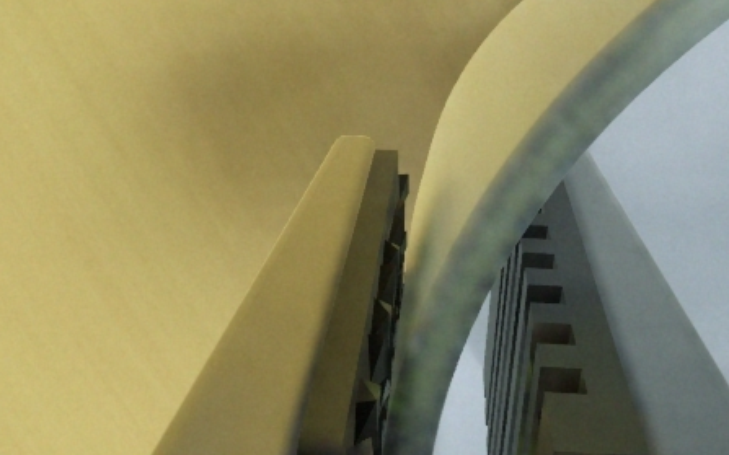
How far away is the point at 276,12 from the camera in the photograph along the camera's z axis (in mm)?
180

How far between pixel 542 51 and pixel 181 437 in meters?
0.035

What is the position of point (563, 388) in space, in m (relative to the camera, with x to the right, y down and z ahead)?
(0.010, 0.008, 0.038)

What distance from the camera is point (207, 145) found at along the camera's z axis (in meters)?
0.189

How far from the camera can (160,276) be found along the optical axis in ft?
0.650

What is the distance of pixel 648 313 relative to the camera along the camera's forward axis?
4.2 cm

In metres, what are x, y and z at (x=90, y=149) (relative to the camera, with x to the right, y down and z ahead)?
(-0.066, -0.019, 0.194)

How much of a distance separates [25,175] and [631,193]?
0.147m

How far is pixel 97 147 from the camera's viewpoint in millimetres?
194

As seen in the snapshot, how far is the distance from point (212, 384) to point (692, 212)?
0.105 m

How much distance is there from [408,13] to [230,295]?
8.0 centimetres

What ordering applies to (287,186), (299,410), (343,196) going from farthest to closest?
(287,186), (343,196), (299,410)

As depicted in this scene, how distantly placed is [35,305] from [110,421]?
3.6 cm

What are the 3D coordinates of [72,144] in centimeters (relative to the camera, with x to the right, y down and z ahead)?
(-7.1, -2.0, 19.5)

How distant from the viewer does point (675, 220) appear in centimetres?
12.3

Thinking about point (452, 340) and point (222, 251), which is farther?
point (222, 251)

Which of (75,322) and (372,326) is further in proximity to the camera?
(75,322)

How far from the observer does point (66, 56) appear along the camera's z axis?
0.625ft

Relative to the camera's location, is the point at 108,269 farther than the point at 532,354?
Yes

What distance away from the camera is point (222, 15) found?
7.17 inches

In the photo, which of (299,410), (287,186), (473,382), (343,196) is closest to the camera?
(299,410)

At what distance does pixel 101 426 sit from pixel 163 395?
0.067 feet

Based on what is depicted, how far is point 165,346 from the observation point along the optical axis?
0.202m
